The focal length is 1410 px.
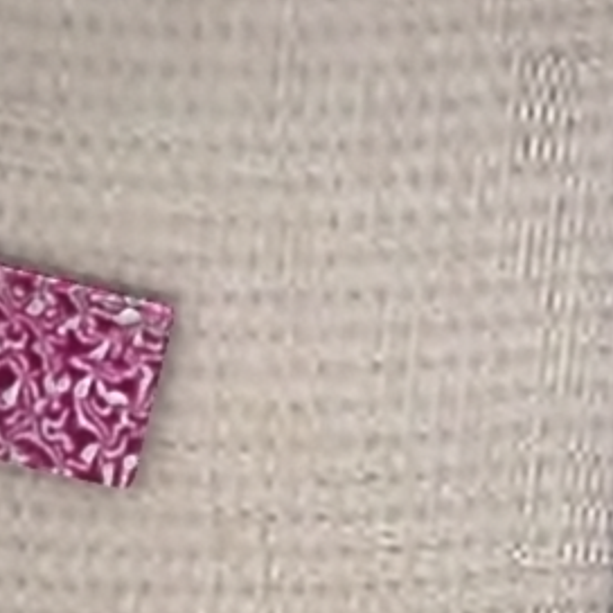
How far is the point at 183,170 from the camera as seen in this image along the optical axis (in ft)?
1.409

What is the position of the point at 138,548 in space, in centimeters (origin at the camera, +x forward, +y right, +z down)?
(44.4, -5.2, 7.6)

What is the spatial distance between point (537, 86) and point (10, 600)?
22.8 centimetres

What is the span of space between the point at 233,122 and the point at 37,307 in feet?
0.267

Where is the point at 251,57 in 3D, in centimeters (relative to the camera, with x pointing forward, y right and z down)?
(42.6, -1.7, -7.5)

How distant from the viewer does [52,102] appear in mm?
426

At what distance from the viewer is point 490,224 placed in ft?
1.428

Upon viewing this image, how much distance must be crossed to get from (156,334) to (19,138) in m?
0.072

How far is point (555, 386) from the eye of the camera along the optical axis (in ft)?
1.451

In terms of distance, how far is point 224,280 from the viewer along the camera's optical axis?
1.425 ft

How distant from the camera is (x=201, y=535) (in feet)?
1.458

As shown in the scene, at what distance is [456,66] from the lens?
42.9cm

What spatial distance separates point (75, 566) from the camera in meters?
0.444

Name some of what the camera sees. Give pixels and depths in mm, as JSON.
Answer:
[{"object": "pink patterned cards", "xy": [75, 404], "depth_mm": 432}]

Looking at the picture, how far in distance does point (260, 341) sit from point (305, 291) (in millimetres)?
21
